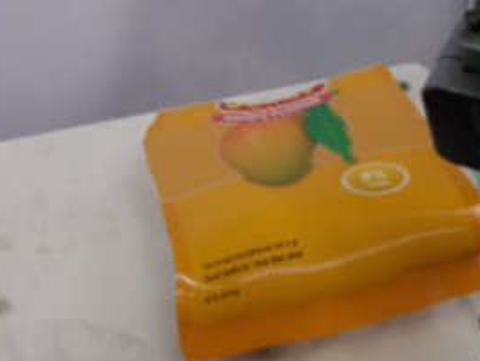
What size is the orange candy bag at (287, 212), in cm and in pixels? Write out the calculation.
Real size ≈ 13.1 cm
Edge pixels: (168, 238), (465, 175)
Size in the image = √((465 − 168)² + (238 − 175)²) = 304 px
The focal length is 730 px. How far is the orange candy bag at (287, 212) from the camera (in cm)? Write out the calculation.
Depth = focal length × real size ÷ size in the image = 730 × 13.1 ÷ 304 = 31.5 cm
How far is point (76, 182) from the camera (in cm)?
44.0
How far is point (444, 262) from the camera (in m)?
0.31
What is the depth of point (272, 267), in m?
0.31
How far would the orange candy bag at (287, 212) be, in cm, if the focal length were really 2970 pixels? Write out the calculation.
Depth = focal length × real size ÷ size in the image = 2970 × 13.1 ÷ 304 = 128.0 cm
